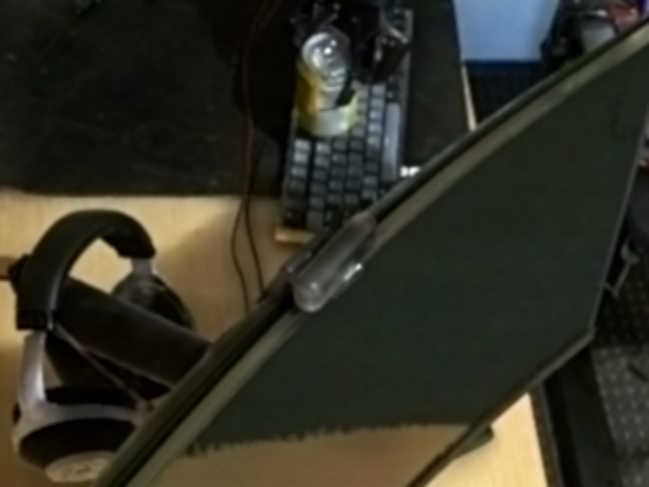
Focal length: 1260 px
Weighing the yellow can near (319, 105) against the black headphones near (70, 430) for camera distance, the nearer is the black headphones.
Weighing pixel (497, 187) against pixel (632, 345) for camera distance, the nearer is pixel (497, 187).
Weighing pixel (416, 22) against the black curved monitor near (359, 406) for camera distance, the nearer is the black curved monitor near (359, 406).
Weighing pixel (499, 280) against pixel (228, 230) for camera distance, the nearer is pixel (499, 280).
